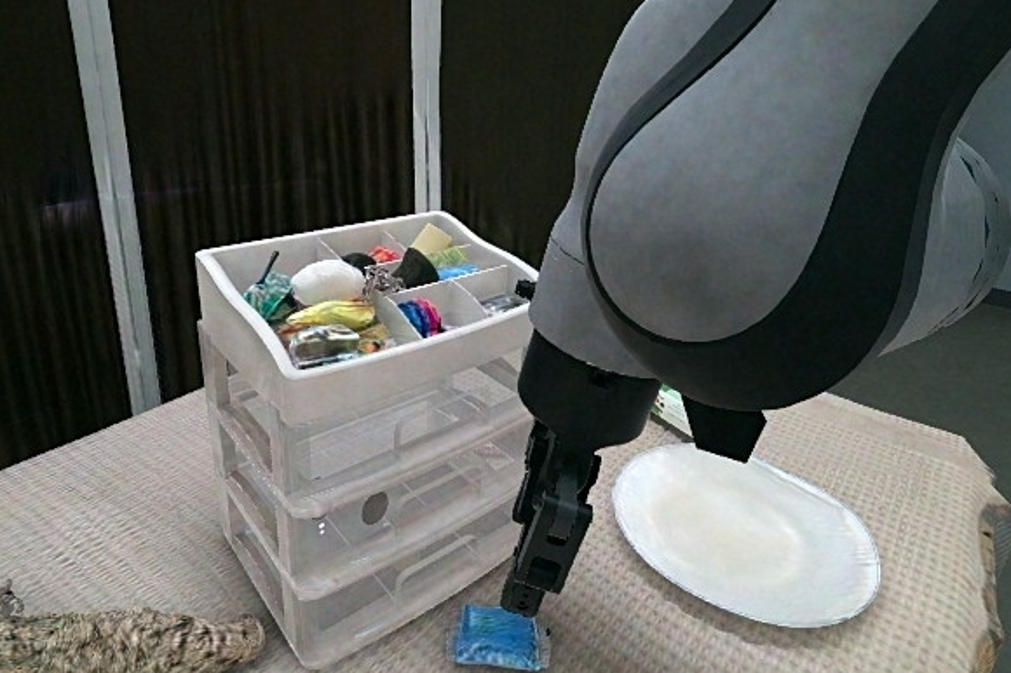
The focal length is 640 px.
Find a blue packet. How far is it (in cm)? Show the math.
Position in the image: (494, 642)
Opposite edges: (446, 631), (550, 642)
Size in the image = sqrt((550 - 446)**2 + (642 - 631)**2) = 105 px
Real size ~ 7.1 cm
Distance from the camera = focal length * real size / size in the image = 640 * 7.1 / 105 = 43.3 cm
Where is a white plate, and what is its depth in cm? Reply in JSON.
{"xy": [774, 523], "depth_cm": 54.8}
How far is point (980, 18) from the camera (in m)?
0.136
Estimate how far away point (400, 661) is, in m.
0.419
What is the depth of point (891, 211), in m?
0.148
